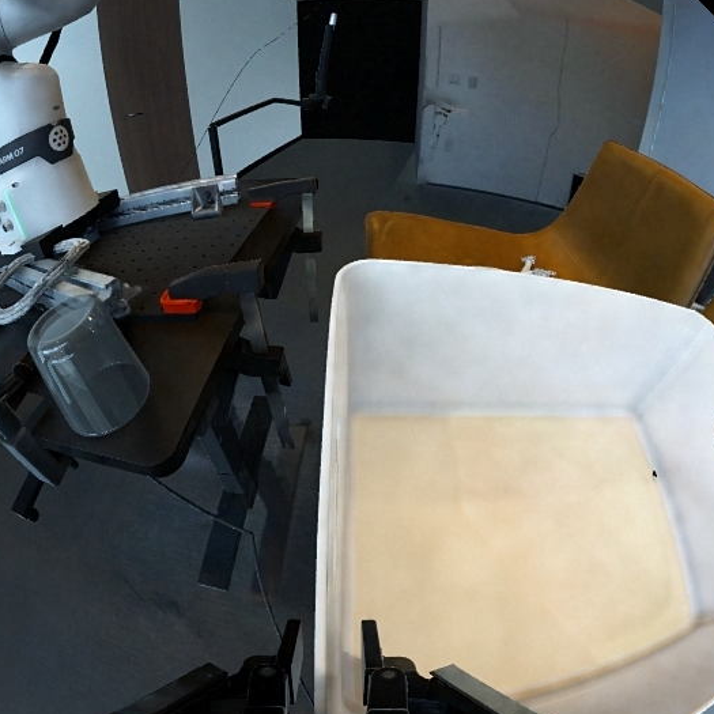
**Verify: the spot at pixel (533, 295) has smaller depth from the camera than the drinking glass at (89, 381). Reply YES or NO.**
NO

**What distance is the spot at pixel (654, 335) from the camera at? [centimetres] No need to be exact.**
27

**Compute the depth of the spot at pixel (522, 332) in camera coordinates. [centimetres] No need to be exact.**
28

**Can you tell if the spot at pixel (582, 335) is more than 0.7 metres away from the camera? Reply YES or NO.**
NO

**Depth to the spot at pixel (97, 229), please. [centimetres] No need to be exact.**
45

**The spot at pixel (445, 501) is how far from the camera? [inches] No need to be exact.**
11

